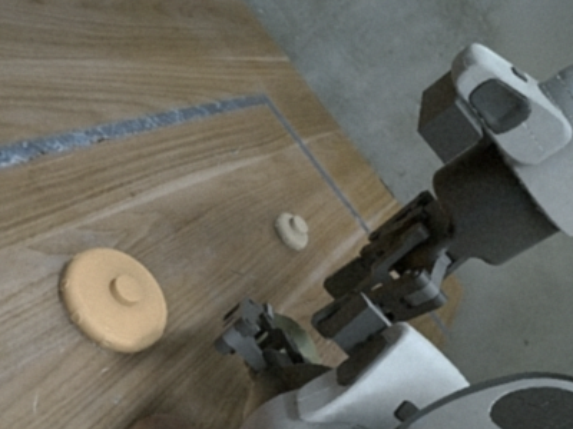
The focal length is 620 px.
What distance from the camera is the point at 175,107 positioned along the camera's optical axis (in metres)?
0.769

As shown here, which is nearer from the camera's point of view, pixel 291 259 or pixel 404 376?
pixel 404 376

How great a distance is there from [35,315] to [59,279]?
1.67 inches

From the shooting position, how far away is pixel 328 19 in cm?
118.2

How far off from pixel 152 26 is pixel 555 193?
65.7 centimetres

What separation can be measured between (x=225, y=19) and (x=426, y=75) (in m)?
0.371

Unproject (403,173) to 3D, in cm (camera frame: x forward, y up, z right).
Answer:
(119.2, 7.7, 22.4)

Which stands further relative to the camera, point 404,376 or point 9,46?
point 9,46

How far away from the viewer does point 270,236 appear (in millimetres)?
752

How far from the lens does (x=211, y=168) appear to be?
2.448 ft

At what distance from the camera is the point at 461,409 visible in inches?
8.59

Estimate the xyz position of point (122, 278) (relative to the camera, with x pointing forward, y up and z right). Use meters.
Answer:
(0.484, -0.051, -0.130)

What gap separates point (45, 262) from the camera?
0.473 meters

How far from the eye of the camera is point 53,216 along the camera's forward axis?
1.668 ft

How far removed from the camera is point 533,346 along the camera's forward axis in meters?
1.170

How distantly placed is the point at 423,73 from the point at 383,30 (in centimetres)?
10.8

